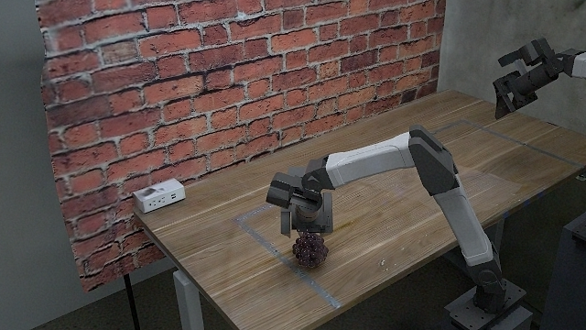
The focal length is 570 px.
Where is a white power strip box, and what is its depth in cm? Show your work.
Position in the image: (155, 194)
Edge pixels: (135, 204), (183, 187)
Size in the image = sqrt((183 - 135)**2 + (204 - 187)**2) = 51 px
True size ~ 15.4 cm
Distance from the camera = focal length * true size / size in the image = 570 * 15.4 / 51 = 172.1 cm
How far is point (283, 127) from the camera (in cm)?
202.5
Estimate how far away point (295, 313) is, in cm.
133.0
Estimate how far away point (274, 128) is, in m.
2.001
